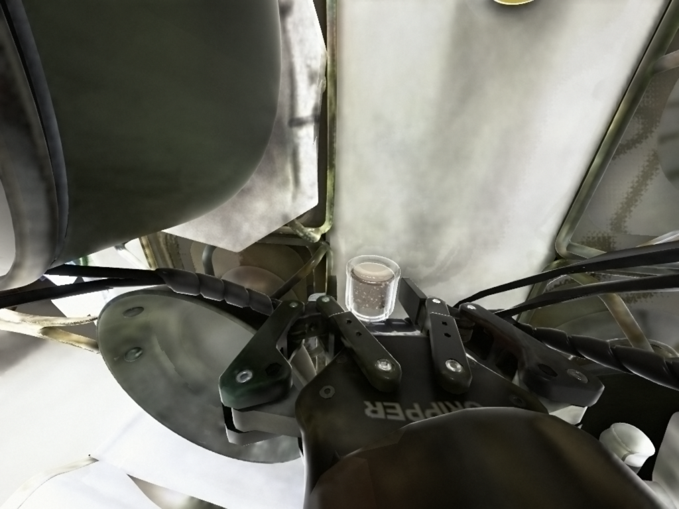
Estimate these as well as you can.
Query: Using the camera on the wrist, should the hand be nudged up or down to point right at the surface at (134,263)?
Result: Move the hand up.
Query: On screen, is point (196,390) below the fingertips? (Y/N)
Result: Y.
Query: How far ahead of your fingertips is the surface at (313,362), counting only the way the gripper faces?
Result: That'd be 6.1 centimeters.
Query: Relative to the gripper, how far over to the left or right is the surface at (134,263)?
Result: That's 21.8 centimeters to the left.
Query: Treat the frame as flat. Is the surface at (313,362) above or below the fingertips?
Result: In the frame, the surface at (313,362) is below the fingertips.
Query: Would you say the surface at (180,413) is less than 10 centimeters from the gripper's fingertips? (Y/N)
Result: N
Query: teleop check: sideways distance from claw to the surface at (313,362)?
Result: 5.6 centimeters to the left or so.
